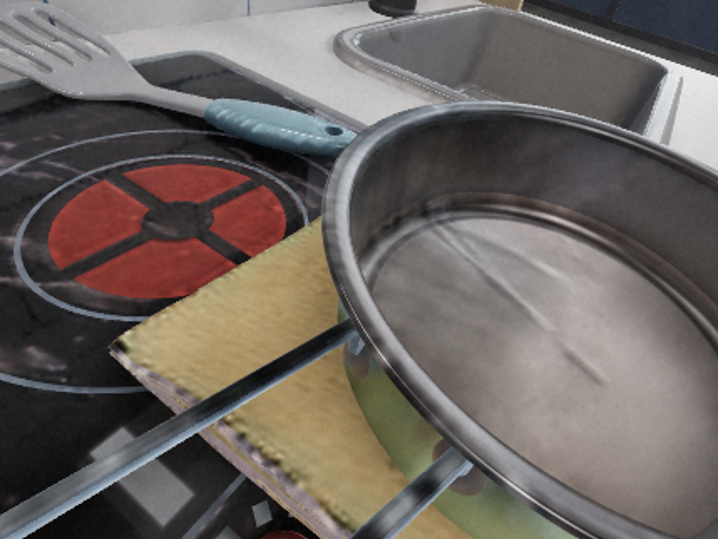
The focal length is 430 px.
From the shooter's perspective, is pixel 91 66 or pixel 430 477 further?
pixel 91 66

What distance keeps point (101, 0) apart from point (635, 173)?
21.8 cm

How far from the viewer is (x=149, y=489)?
69 millimetres

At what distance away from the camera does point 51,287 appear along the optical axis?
93 millimetres

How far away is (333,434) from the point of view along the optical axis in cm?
7.0

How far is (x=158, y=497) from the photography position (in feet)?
0.23

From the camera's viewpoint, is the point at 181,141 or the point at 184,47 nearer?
the point at 181,141

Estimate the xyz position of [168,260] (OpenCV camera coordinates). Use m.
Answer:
(-0.041, -0.003, 0.101)

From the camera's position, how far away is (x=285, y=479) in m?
0.07

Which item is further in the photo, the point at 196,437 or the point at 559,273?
the point at 559,273

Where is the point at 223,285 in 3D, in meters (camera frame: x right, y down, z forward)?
(-0.025, 0.002, 0.089)

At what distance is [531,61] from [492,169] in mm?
318

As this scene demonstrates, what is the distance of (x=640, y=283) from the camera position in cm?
10.2

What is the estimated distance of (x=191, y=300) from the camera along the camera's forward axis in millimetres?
85

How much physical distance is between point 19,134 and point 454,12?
0.30m

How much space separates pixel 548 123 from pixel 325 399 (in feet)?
0.27

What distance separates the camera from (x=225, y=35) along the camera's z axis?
218 millimetres
